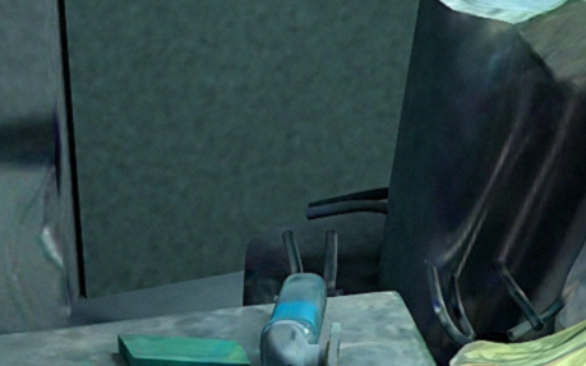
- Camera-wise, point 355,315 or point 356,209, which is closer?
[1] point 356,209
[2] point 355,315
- [2] point 355,315
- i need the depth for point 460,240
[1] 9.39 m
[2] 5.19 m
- [2] 5.19 m
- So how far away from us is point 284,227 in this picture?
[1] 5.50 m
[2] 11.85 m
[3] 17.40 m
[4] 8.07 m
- [1] 5.50 m
